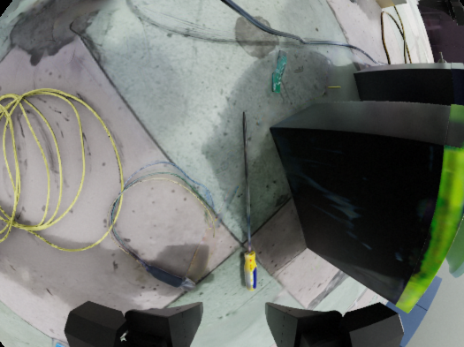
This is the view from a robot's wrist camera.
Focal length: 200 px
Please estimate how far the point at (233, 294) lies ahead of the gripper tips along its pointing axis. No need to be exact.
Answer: 7 centimeters
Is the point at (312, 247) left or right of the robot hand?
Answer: Right
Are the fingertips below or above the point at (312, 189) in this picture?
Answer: Below
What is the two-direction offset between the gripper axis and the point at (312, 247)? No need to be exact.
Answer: Right 10 centimeters, up 3 centimeters
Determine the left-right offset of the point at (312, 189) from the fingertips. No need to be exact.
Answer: Right 7 centimeters
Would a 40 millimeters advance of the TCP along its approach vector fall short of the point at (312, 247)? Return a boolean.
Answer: True
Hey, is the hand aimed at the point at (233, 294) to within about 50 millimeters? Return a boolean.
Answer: True
